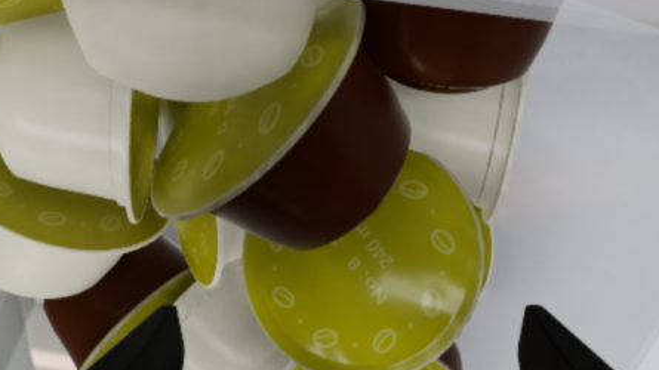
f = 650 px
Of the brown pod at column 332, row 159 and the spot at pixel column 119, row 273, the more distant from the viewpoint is the spot at pixel column 119, row 273.
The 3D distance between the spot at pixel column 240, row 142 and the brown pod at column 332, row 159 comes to 0.6 inches.
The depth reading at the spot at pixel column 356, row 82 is 4.5 inches.
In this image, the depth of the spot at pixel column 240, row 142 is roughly 4.3 inches.
